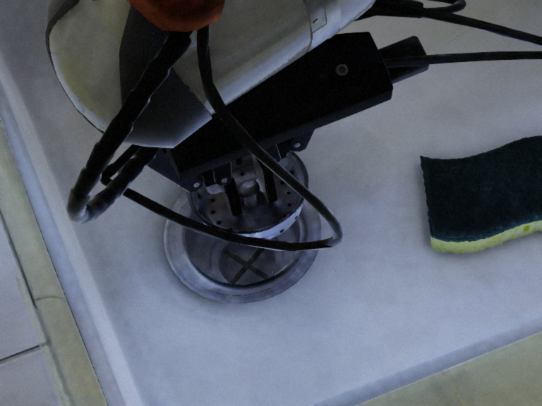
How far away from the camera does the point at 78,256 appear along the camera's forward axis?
3.816 ft

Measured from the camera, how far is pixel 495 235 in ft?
4.013

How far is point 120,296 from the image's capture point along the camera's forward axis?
123.2 centimetres

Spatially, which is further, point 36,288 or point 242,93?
point 36,288

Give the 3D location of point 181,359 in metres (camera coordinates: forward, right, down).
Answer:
(1.207, -0.062, 0.109)

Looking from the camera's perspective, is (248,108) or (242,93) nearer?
(242,93)

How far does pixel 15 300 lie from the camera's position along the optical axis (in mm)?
1028

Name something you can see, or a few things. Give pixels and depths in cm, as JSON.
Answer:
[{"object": "sponge", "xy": [491, 193], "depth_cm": 123.2}]

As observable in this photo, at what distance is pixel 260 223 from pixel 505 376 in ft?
0.818

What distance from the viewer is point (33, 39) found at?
1.305 m

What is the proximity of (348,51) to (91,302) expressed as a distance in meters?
0.244

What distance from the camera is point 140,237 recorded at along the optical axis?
1.263 metres

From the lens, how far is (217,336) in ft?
3.989

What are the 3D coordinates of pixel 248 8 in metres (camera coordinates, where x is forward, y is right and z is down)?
(0.850, -0.011, -0.095)

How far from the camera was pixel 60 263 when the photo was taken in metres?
1.065

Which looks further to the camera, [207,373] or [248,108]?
[207,373]

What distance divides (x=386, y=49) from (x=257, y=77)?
14.9cm

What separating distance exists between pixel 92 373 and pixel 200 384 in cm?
19.7
